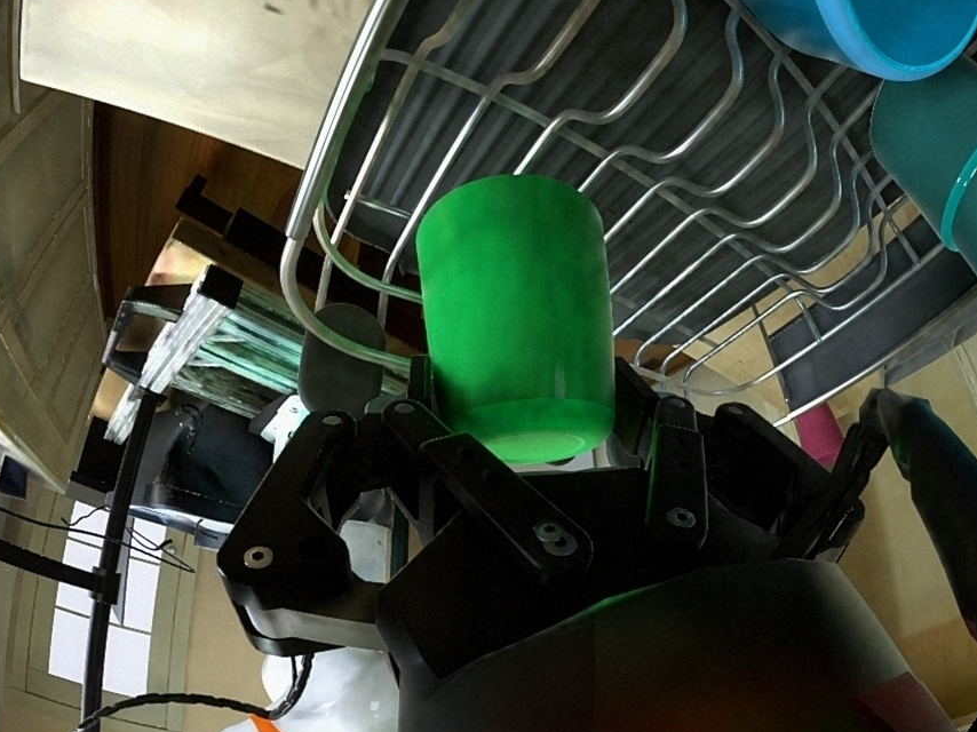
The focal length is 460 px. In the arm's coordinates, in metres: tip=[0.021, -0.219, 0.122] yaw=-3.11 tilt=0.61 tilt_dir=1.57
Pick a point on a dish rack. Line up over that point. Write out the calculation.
Dish rack: pixel (333, 361)
Spot straight below the gripper: (495, 194)
Error right in the image ≈ -0.075 m
Error up in the image ≈ -0.024 m
Image right, in the arm's axes = (cos(yaw), sin(yaw)) = (cos(-3.11), sin(-3.11)) = (-1.000, -0.032)
Image up, in the arm's axes = (-sin(yaw), cos(yaw)) = (0.032, -1.000)
Move = error right × image right + error up × image up = -0.075 × (-1.000, -0.032) + (-0.024) × (0.032, -1.000) = (0.074, 0.026) m
Goal = tip + move = (0.021, -0.219) + (0.074, 0.026) = (0.095, -0.193) m
Distance to move = √(0.074² + 0.026²) = 0.078 m
Already lined up (within 0.02 m)? 0.078 ≥ 0.02, so no
